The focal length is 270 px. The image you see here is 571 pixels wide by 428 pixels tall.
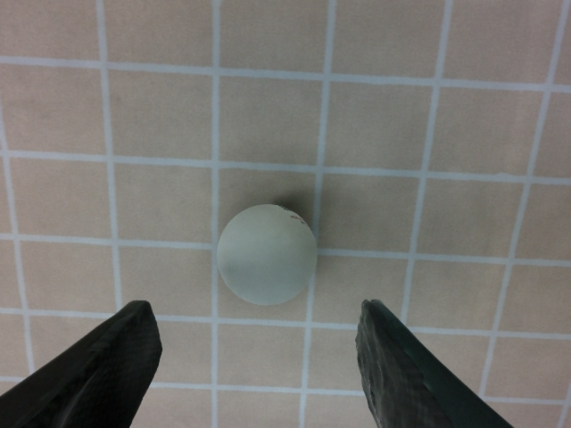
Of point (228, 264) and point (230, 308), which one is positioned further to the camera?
point (230, 308)

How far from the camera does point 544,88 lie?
11.8 cm

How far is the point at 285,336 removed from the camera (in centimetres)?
14.1

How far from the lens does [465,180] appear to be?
125 mm

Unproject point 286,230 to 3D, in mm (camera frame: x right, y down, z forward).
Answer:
(0, 6, 96)

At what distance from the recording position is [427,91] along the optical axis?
11.8cm

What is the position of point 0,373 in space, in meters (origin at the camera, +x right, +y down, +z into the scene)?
(-0.151, 0.084, 0.144)

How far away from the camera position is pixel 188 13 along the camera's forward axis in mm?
113

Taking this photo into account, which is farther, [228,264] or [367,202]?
[367,202]

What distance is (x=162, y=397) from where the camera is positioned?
147 millimetres

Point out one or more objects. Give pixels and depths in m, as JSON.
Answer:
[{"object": "white table tennis ball", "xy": [267, 252], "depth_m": 0.092}]

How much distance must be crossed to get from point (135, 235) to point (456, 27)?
0.17 m

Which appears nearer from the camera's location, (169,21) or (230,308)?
(169,21)

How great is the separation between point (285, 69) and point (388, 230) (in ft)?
0.28

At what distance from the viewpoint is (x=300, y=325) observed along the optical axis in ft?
0.46

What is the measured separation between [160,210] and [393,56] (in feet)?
0.41

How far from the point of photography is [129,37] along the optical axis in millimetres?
115

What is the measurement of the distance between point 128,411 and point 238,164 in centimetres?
9.3
